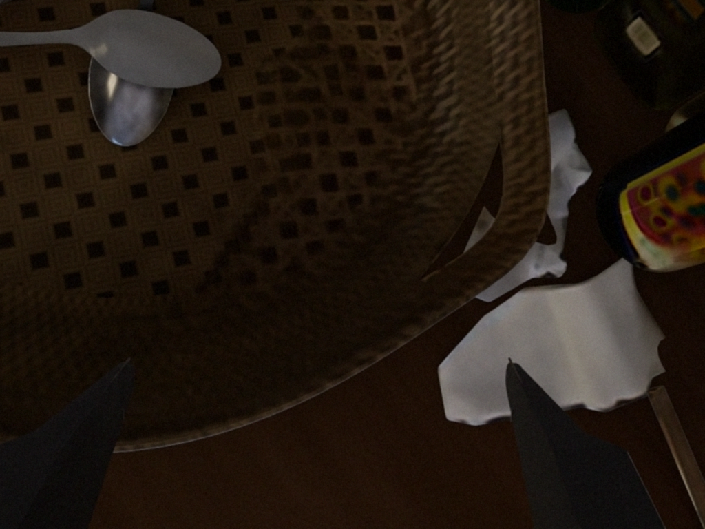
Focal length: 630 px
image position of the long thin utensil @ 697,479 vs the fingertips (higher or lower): Lower
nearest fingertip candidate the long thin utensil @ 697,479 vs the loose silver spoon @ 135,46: The loose silver spoon
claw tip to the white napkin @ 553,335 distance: 26.7 cm
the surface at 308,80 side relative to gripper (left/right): Left
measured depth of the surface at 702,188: 31.5 cm
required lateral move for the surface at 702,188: Right
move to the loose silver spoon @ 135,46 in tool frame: Left by 10.3 cm, up by 2.8 cm, forward by 22.0 cm
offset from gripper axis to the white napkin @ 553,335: Right by 12.8 cm, down by 13.3 cm
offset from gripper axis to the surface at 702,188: Right by 18.3 cm, down by 3.3 cm
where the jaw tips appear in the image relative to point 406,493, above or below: Above
